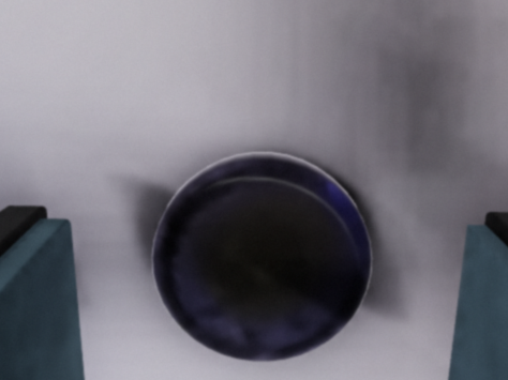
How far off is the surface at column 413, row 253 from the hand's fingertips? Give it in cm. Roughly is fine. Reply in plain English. 3 cm, roughly.
